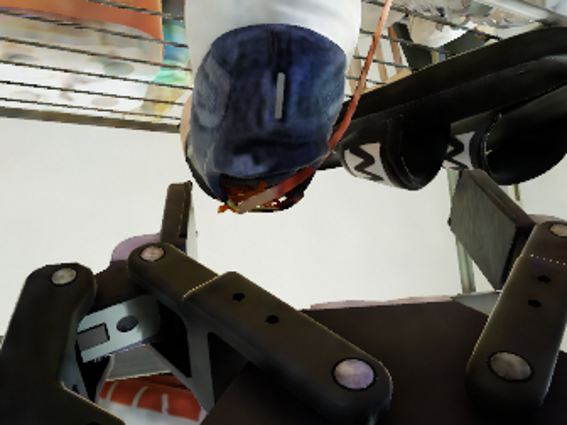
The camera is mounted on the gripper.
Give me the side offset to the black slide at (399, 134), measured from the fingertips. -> right: 111 mm
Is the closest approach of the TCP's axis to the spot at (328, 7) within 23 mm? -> nope
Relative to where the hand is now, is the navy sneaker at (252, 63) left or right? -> left
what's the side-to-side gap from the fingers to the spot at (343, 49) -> right: 32 mm
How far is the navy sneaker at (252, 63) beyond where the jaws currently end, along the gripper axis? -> 99 mm
